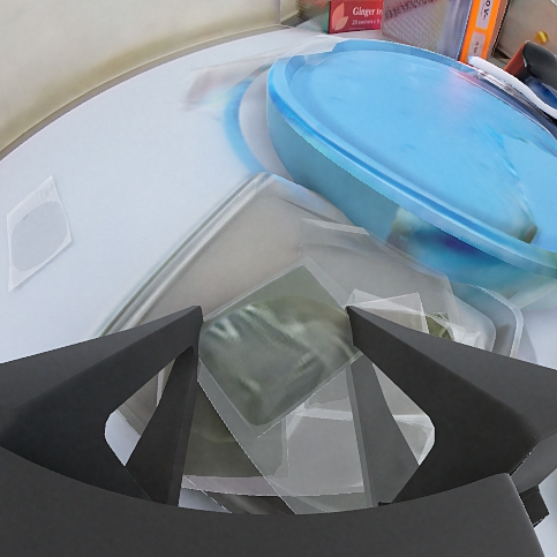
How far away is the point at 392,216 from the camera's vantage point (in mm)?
121

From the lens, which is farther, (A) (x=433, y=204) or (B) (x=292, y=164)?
(B) (x=292, y=164)

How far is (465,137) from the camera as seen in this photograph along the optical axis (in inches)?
6.06

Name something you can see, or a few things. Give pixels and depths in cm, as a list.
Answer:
- clear flat packet (30,243): 15.5 cm
- blue round lid (495,197): 12.5 cm

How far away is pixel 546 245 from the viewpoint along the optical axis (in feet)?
0.389

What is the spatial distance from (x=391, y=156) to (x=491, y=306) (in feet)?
0.304

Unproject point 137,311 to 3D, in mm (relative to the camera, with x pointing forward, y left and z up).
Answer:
(125, 65, -16)

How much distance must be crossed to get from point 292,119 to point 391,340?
0.131 meters

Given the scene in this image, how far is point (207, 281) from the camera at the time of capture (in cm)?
13.6

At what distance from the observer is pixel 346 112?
0.523 ft

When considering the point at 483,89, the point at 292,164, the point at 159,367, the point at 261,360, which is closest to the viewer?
the point at 159,367

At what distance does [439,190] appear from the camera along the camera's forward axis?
0.128m

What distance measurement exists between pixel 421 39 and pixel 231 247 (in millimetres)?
402

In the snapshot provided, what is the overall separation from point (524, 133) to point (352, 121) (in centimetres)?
17.9

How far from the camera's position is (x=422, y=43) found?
0.906 ft

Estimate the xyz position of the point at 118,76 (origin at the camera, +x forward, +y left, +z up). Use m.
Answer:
(0.290, 0.218, 0.272)

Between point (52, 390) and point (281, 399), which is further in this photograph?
point (281, 399)

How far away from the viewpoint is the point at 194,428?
88 mm
